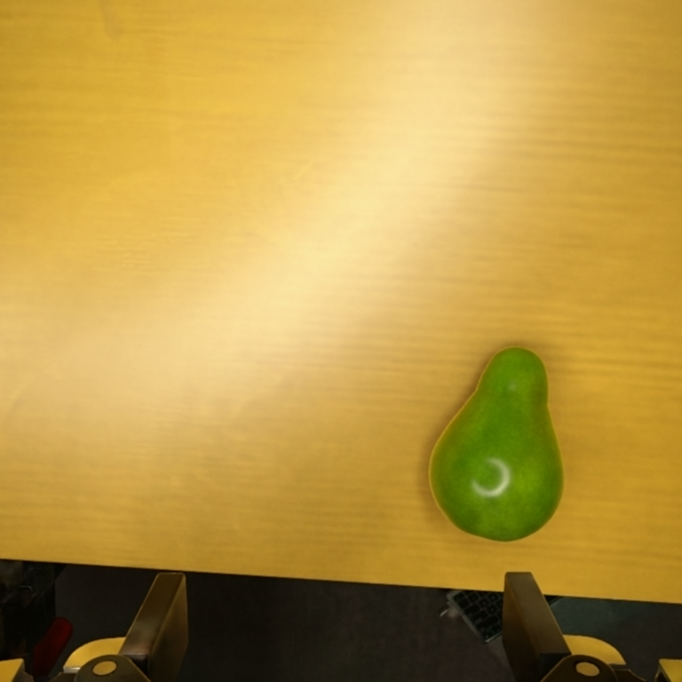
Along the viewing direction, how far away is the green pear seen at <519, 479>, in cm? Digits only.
33.5

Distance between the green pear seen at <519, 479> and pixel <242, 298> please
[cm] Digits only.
17.0

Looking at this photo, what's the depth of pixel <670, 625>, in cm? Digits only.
123.3

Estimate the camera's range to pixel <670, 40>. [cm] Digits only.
35.7

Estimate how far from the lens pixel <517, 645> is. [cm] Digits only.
18.0

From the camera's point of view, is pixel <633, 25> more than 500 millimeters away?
No.

